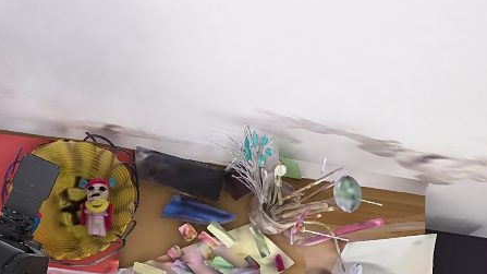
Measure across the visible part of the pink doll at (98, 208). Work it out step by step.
Physical size ≈ 9.4 cm
Edges: (98, 177), (98, 236)
Apparent size = 236 − 177 = 59 px
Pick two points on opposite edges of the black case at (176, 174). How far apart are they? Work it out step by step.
Physical size ≈ 5.8 cm
Edges: (172, 191), (181, 158)
Apparent size = √((181 − 172)² + (191 − 158)²) = 34 px
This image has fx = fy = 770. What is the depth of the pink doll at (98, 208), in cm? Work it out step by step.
Depth = focal length × physical size ÷ apparent size = 770 × 9.4 ÷ 59 = 122.7 cm
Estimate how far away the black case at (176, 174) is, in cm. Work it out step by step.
Depth = focal length × physical size ÷ apparent size = 770 × 5.8 ÷ 34 = 131.4 cm
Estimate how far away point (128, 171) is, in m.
1.23
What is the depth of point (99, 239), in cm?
122.2
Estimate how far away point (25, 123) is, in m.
1.29
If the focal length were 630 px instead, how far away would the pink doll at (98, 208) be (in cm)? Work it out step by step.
Depth = focal length × physical size ÷ apparent size = 630 × 9.4 ÷ 59 = 100.4 cm
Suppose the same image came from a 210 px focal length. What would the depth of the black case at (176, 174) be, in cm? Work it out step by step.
Depth = focal length × physical size ÷ apparent size = 210 × 5.8 ÷ 34 = 35.8 cm
